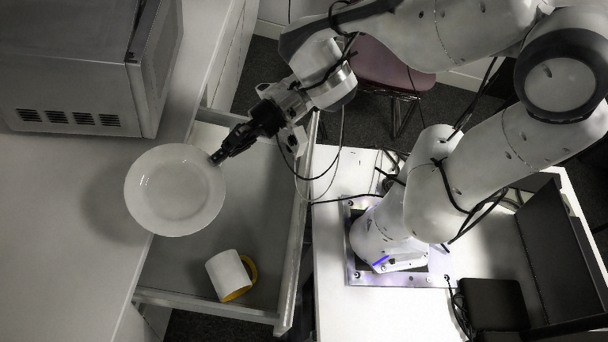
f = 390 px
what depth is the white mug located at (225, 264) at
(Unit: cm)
~90.5 centimetres

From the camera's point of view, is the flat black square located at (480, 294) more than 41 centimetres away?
Yes

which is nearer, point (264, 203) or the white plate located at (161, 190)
The white plate located at (161, 190)

